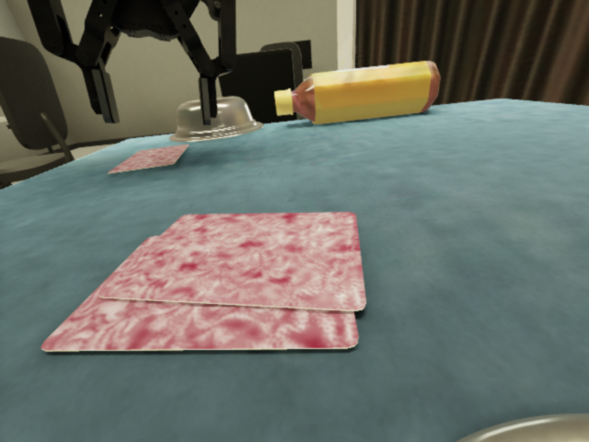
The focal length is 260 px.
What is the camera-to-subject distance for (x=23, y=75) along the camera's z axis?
141.7cm

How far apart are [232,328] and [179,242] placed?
0.176 feet

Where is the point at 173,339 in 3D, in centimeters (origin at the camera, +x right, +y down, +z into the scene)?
(-3.2, 3.2, 6.8)

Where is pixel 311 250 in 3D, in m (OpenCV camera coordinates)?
(0.006, 0.011, 0.094)

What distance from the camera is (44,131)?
1556 millimetres

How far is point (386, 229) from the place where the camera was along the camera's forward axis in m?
0.11

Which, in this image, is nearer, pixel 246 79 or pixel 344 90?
pixel 344 90

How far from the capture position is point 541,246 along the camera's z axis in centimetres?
8.9

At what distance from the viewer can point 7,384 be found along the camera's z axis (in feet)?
0.21

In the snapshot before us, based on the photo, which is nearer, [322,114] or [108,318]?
[108,318]

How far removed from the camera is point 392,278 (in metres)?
0.08

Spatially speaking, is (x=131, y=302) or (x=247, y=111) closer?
(x=131, y=302)

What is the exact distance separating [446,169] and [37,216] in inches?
10.00

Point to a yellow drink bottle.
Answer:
(334, 98)

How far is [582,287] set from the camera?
72 millimetres

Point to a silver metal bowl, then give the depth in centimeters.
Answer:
[230, 110], 33.1 centimeters

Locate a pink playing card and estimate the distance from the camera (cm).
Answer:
[290, 256], 9.2 cm

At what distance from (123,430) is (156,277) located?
0.149 feet

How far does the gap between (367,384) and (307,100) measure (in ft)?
1.06

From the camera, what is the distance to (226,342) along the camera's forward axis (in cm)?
6.6
